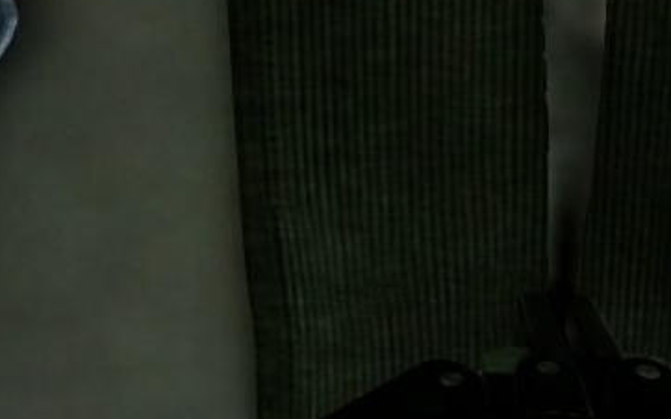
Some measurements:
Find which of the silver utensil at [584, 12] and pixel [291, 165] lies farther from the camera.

pixel [291, 165]

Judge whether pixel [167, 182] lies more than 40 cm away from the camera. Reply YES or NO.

NO

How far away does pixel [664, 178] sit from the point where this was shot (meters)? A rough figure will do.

0.18 m

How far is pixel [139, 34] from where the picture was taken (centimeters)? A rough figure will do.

18 cm

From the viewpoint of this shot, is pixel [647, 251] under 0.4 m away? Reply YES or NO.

YES

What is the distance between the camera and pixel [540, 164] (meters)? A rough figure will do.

0.18 m

